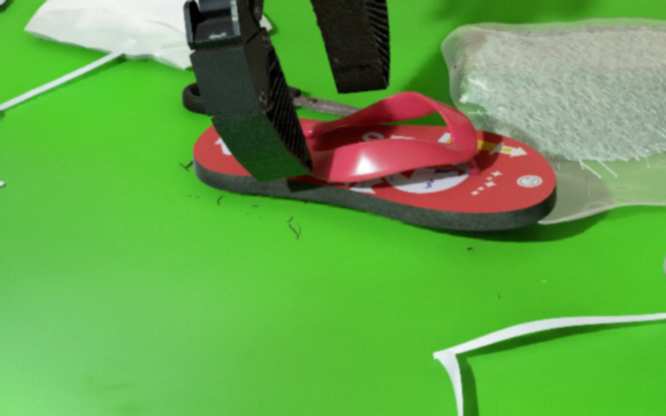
<question>Pixel x=58, y=77 is how far from the thin curved white strip seen at x=591, y=319?
a: 197 millimetres
b: 329 millimetres</question>
<answer>b</answer>
<question>How much distance lies between pixel x=7, y=242 and the red flip flop seen at x=488, y=167, point to point?
a: 124 millimetres
b: 217 millimetres</question>
<answer>b</answer>
<question>Compute the norm of the vector from pixel x=319, y=83 to pixel x=359, y=363.
a: 2364 millimetres
b: 253 millimetres
c: 533 millimetres
d: 1122 millimetres</question>
<answer>b</answer>
<question>Depth of the thin curved white strip seen at x=591, y=319 from the viewer?
a: 562 millimetres
b: 352 millimetres
c: 897 millimetres</question>
<answer>c</answer>
<question>What's the spatial distance between pixel x=157, y=29 and pixel x=167, y=239?
a: 348 millimetres
b: 190 millimetres
c: 637 millimetres
d: 104 millimetres</question>
<answer>b</answer>
<question>Depth of pixel x=102, y=52 from the viewer?
a: 3295 millimetres
b: 646 millimetres
c: 1112 millimetres
d: 1914 millimetres</question>
<answer>c</answer>
<question>in the picture how much farther away pixel x=157, y=29 is than pixel x=359, y=363
a: 397 millimetres
b: 139 millimetres
c: 235 millimetres</question>
<answer>c</answer>
<question>Depth estimate for pixel x=58, y=77, please.
a: 501 millimetres
b: 1085 millimetres
c: 107 millimetres
d: 231 millimetres</question>
<answer>b</answer>
